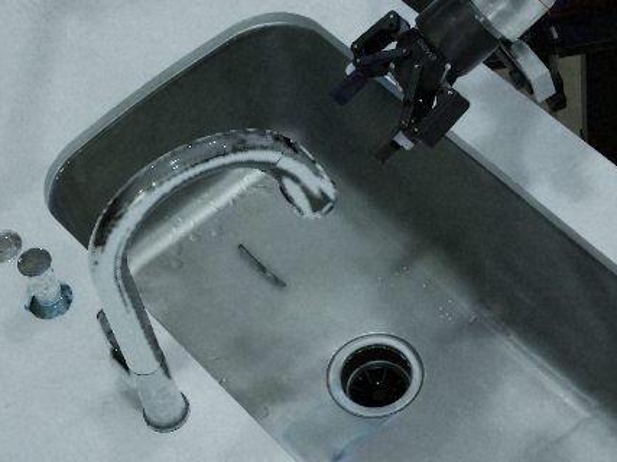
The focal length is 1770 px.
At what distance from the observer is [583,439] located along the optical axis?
207.6 centimetres

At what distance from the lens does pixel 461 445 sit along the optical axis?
209.7 centimetres

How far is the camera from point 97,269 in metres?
1.636

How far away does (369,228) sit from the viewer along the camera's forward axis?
7.487 feet

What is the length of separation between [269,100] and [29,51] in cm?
32.0

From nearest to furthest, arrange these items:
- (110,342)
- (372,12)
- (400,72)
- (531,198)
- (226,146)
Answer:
(226,146)
(400,72)
(110,342)
(531,198)
(372,12)

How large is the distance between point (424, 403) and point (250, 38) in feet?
1.654

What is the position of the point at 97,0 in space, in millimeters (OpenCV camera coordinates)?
(-267, -292, 2244)

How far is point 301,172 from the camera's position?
1657 mm

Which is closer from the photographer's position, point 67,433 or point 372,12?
point 67,433

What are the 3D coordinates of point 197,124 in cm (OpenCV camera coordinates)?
(-14.2, -13.6, 226.1)

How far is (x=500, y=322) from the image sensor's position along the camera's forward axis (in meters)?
2.175

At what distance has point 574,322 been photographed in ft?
6.839

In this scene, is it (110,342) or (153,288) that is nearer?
(110,342)

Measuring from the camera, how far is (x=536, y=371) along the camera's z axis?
2133 millimetres

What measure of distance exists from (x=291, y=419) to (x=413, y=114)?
0.582 meters

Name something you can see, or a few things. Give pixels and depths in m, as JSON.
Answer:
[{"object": "shiny metal cylinder", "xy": [39, 267], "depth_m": 1.921}]

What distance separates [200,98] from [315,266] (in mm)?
259
